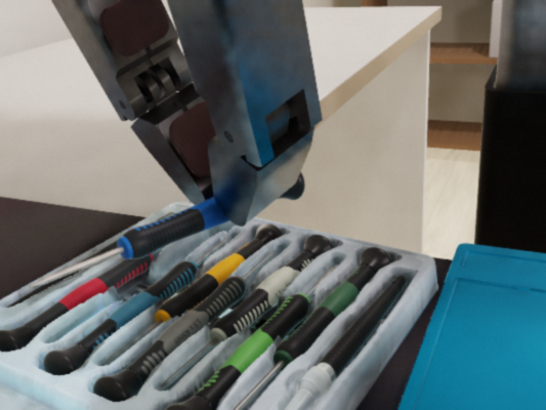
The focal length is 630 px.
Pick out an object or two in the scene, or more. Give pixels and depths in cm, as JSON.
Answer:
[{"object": "black craft knife", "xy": [342, 350], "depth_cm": 26.6}]

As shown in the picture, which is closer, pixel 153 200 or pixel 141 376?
pixel 141 376

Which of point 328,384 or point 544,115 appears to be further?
point 544,115

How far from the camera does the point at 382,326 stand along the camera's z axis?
0.922 ft

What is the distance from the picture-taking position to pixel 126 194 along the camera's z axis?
1.639 ft

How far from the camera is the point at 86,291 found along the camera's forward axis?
0.327 metres

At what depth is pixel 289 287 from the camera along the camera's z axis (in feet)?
1.037

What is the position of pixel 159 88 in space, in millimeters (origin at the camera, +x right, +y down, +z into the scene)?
(-53, -54, 293)

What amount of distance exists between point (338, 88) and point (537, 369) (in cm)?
54.7

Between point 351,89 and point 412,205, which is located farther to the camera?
point 412,205

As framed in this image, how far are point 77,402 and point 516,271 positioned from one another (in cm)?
23.5

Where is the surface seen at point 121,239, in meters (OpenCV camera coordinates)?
(-0.063, 0.014, 0.262)

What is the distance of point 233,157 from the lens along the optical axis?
0.806 feet

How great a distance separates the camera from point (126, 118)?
302 mm

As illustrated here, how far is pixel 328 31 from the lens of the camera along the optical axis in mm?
1147

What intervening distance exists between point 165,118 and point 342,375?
5.38 inches

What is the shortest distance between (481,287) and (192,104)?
17.8 centimetres

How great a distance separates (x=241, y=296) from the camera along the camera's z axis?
32.4cm
